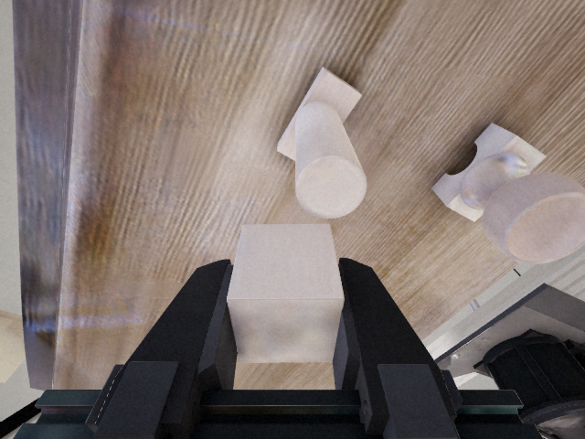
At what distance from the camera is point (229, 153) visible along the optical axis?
0.23 m

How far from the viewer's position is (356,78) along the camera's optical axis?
19.5 cm

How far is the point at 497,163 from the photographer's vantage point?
0.616 feet

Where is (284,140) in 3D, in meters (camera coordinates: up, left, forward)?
(0.055, 0.005, 0.203)

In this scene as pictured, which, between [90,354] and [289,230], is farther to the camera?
[90,354]

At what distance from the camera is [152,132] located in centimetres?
21.6

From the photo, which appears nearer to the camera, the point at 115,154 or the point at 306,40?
the point at 306,40

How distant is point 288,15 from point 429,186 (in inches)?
6.40

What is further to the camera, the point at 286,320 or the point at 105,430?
the point at 286,320

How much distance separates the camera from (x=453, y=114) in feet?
0.68

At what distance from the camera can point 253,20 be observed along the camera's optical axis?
17.7cm

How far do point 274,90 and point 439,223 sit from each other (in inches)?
7.13

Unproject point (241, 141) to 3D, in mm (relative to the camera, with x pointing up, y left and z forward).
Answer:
(59, 38, 220)

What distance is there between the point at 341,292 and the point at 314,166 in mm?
58

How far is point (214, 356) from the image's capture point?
0.06 m

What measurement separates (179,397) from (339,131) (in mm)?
125

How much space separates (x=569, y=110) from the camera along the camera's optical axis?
20.5 centimetres
